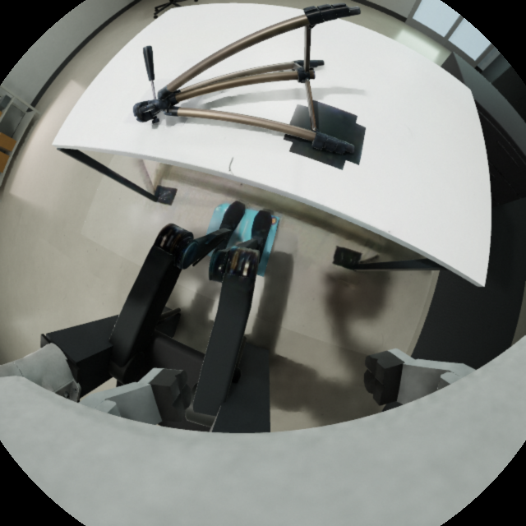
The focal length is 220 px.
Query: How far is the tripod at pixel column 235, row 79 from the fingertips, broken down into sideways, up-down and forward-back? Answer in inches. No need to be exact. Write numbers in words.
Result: two inches left, fifteen inches up and eight inches forward
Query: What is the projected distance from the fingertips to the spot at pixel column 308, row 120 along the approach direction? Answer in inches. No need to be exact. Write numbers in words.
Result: eleven inches
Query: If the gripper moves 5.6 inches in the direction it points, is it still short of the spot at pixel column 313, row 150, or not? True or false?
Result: true
